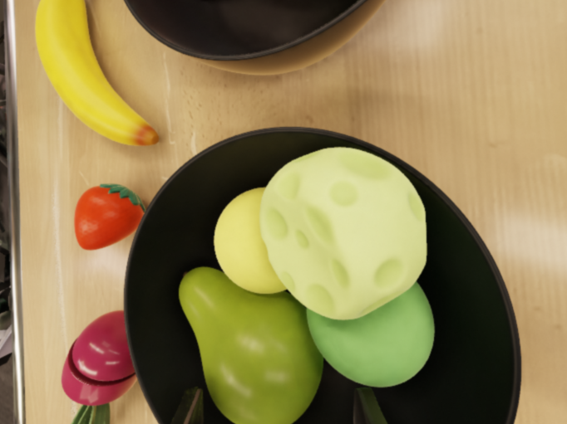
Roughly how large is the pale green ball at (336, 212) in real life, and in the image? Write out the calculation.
Real span ≈ 5.9 cm
Edge pixels: (307, 154), (382, 305)
Span in the image = √((382 − 307)² + (305 − 154)²) = 169 px
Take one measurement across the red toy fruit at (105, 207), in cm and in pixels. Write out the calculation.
Real span ≈ 4.3 cm
Edge pixels: (98, 185), (117, 242)
Span in the image = √((117 − 98)² + (242 − 185)²) = 60 px
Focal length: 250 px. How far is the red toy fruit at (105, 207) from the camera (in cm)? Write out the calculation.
Distance = focal length × real span / span in the image = 250 × 4.3 / 60 = 17.9 cm
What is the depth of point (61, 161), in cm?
24.2
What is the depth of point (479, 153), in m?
0.14
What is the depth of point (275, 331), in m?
0.12
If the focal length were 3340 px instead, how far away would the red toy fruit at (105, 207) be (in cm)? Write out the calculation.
Distance = focal length × real span / span in the image = 3340 × 4.3 / 60 = 239.4 cm
